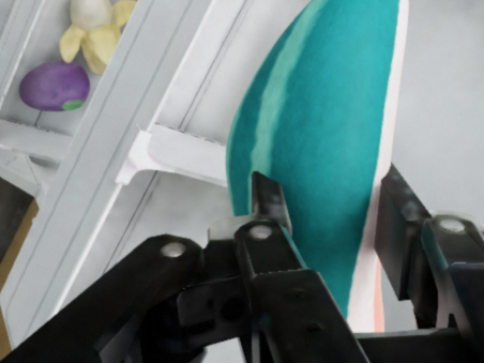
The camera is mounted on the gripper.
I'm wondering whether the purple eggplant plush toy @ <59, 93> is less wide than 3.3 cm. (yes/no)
no
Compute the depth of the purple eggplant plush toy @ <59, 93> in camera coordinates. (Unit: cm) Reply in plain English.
73.6 cm.
